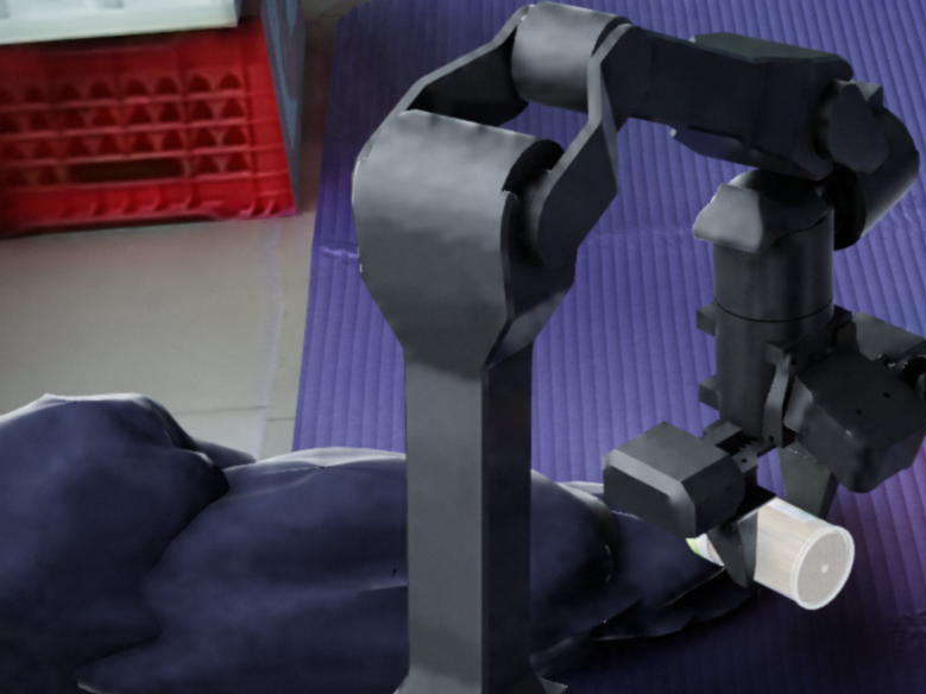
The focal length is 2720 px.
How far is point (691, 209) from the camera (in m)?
1.825
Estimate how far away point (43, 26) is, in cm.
172.3
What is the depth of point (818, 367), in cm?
128.3
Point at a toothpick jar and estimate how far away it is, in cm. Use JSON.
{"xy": [811, 580], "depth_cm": 134.7}
